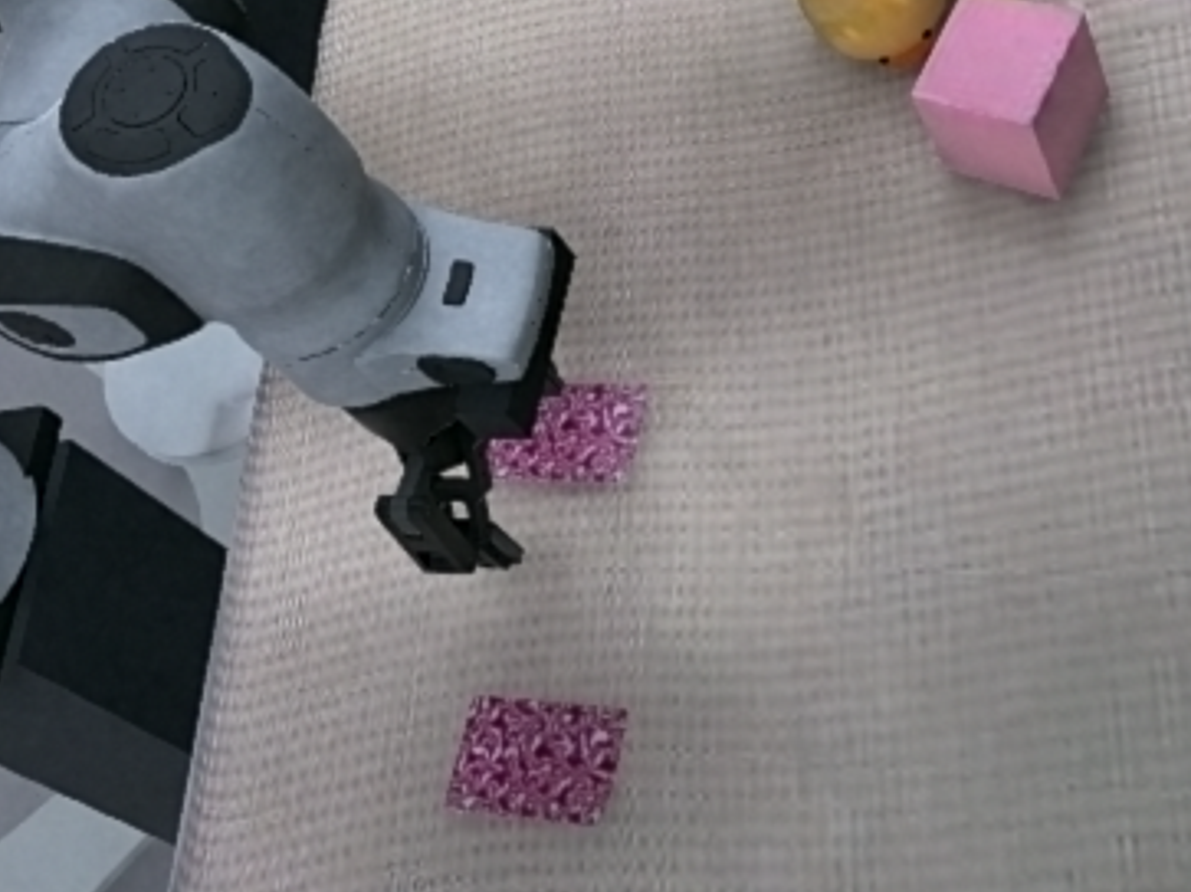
How wide must the gripper open to fit around the pink patterned cards at (516, 782)? Roughly is fine.

Measured across, the pink patterned cards at (516, 782) comes to 6cm.

From the camera, how far is the pink patterned cards at (516, 782)? Roughly is fine.

Seen from the camera, the pink patterned cards at (516, 782) lies at a depth of 95cm.

From where this photo was taken, how far away is the pink cube at (972, 100)? Roughly is fine.

Looking through the camera, the pink cube at (972, 100) is about 98cm away.

